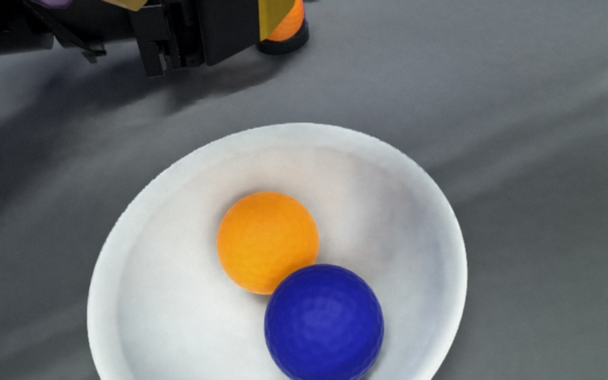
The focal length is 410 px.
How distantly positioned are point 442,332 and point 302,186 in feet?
0.288

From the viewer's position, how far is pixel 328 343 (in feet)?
0.376

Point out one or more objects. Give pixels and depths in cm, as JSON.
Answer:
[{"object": "orange golf ball", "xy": [245, 236], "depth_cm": 13.9}, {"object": "blue golf ball", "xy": [335, 302], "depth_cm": 11.9}]

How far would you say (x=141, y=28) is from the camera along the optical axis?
0.729 feet

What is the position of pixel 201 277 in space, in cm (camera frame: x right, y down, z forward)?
(-4.1, 3.5, 16.5)

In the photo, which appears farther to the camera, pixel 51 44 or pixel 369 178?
pixel 51 44

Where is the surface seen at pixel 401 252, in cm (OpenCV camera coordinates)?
(3.6, 2.3, 15.1)

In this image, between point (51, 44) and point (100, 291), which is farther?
point (51, 44)

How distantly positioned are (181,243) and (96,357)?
58 mm

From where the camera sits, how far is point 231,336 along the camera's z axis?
0.156 metres

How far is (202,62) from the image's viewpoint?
255 millimetres

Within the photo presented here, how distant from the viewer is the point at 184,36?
24.7 centimetres

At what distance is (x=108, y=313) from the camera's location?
0.122 metres

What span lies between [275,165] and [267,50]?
0.499ft

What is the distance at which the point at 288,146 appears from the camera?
16.3 cm

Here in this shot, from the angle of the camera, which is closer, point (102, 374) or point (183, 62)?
point (102, 374)

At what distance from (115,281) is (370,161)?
9.5 cm

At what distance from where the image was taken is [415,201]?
0.139 meters
